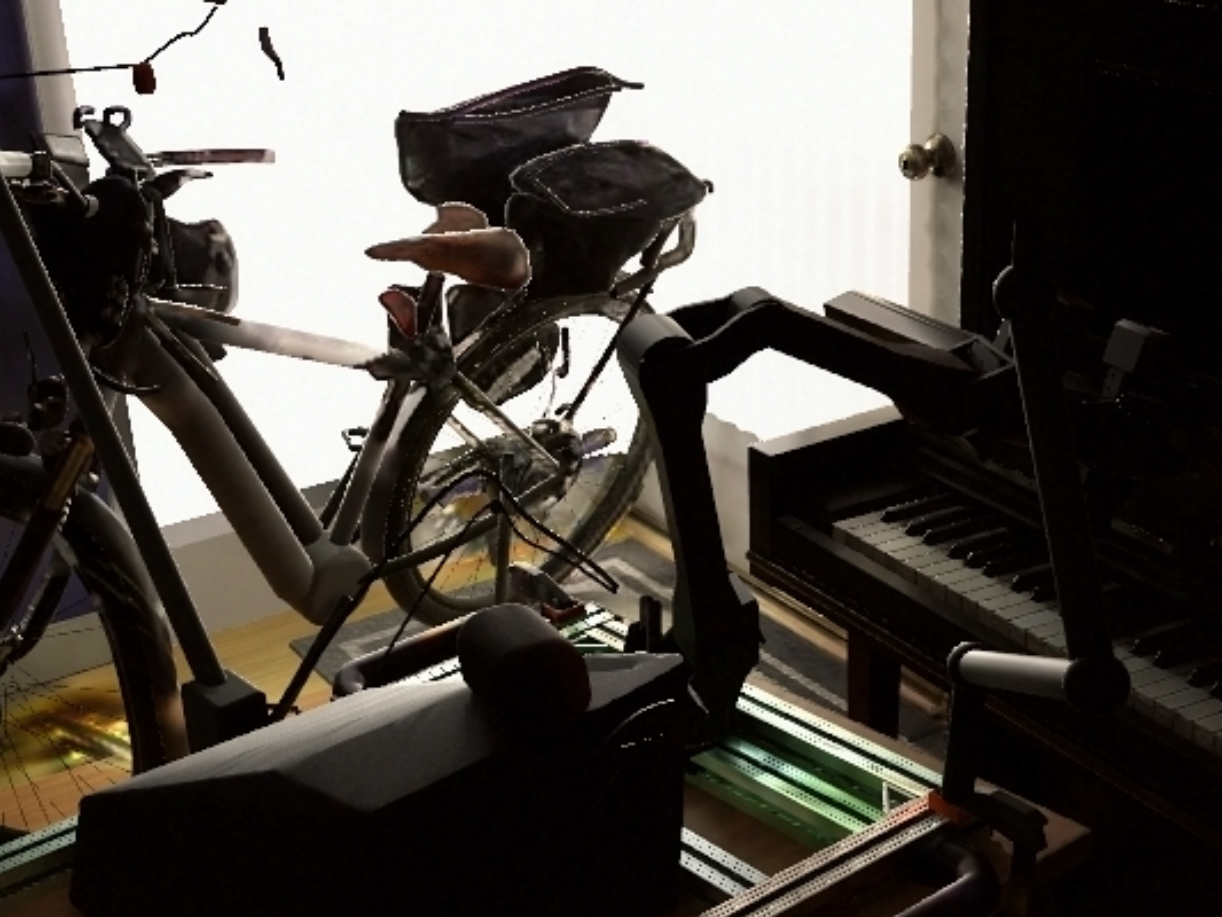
**Can I get the width of the short dark cylinder? Use cm. Reply in plain English.**
Best guess: 7cm.

**Please report the distance between the lens and the bicycle near (555, 239). Use cm. Reply in plain English.**
Its depth is about 313cm.

